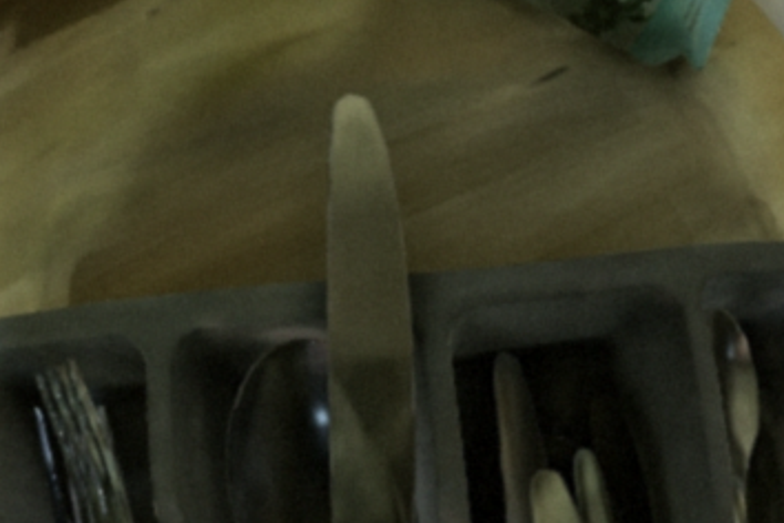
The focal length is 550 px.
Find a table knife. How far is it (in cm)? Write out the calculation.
Location: (355, 306)
Edge pixels: (329, 470), (416, 470)
Size in pixels = 416 - 329 = 87 px
True size ≈ 1.8 cm
Depth = focal length · true size / size in pixels = 550 · 1.8 / 87 = 11.4 cm
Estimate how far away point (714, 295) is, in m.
0.133
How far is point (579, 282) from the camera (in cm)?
12.0
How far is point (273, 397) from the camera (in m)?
0.131
